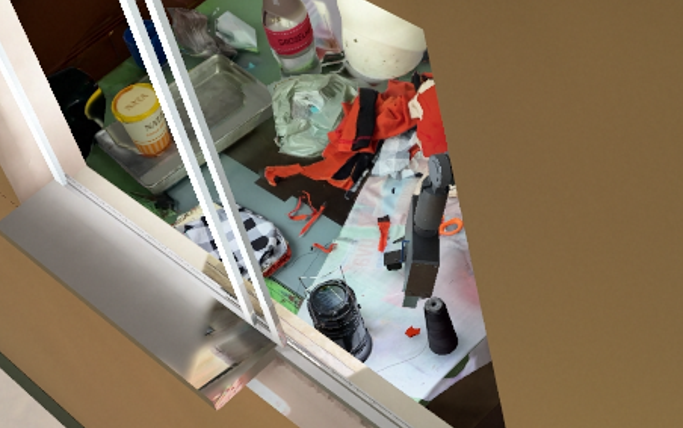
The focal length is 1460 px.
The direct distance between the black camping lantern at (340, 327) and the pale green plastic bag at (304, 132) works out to 1.8 feet.
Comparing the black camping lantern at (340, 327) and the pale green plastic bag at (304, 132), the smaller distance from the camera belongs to the black camping lantern.
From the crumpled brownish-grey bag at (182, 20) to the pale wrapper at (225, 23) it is 0.4 feet.
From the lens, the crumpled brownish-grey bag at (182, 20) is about 10.3 feet away.
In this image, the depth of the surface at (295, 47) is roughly 9.6 feet.
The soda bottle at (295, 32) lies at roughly 9.6 feet from the camera.
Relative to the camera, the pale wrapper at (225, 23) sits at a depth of 10.5 feet.
